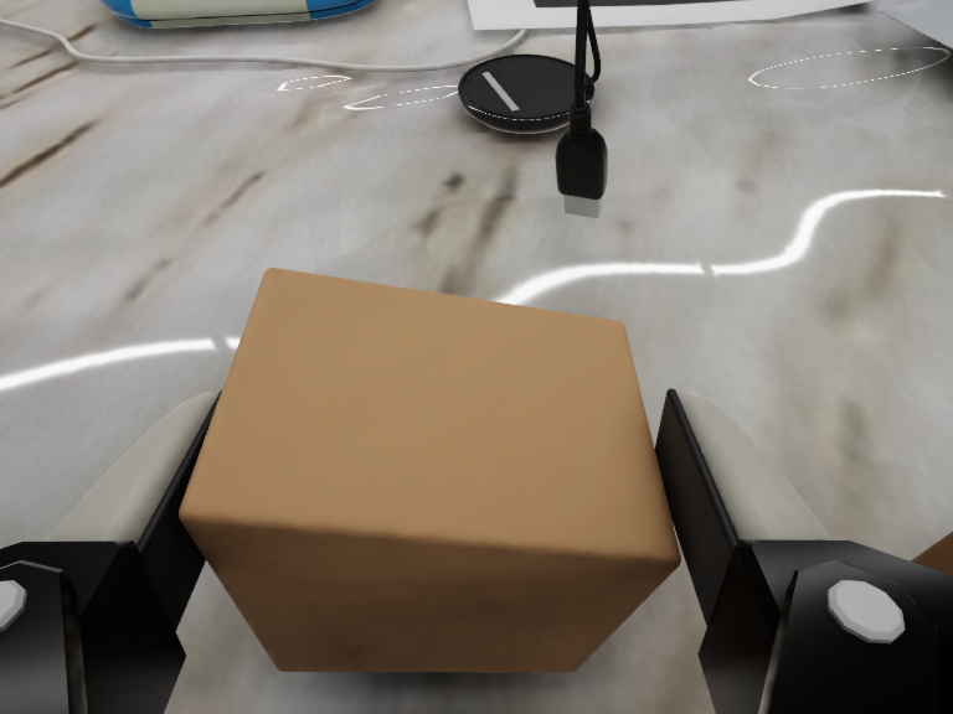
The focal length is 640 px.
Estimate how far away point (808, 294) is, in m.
0.214
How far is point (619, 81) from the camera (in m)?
0.308
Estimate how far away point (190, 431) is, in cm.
9.6
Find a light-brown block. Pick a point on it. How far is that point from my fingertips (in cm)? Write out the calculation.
Where the fingertips would meet: at (450, 399), depth ≈ 11.5 cm
Light-brown block: at (345, 467), depth ≈ 9.2 cm
Forward = object depth − fingertip depth = 9.2 − 11.5 = -2.3 cm
Right of the fingertips ≈ -1.4 cm
Down from the fingertips ≈ 0.8 cm
Straight-line distance = √(forward² + right² + down²) = √((-2.3)² + (-1.4)² + 0.8²) = 2.8 cm
